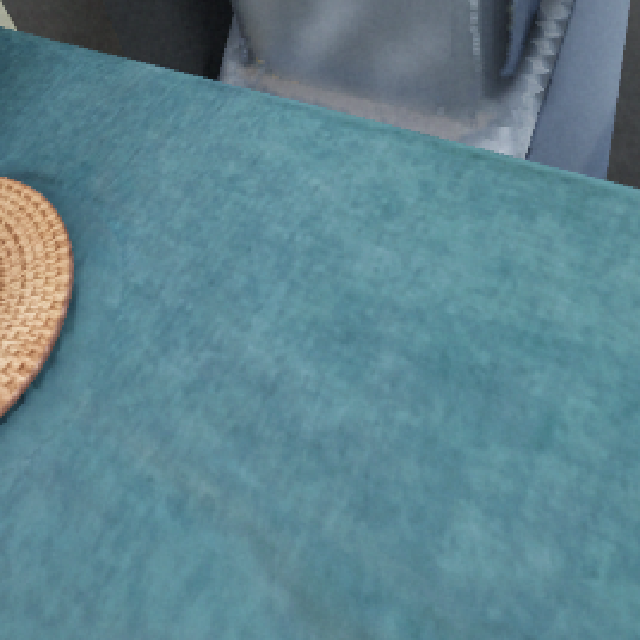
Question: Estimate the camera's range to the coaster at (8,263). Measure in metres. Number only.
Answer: 0.325

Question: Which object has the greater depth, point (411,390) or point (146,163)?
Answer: point (146,163)

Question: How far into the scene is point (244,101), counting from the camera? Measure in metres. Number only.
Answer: 0.365

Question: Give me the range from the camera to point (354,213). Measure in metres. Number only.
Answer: 0.320

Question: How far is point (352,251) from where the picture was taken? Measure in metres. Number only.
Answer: 0.311

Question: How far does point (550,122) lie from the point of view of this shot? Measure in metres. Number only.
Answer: 0.570

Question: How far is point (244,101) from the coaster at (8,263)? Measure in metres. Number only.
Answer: 0.134

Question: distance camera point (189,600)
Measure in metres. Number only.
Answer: 0.255

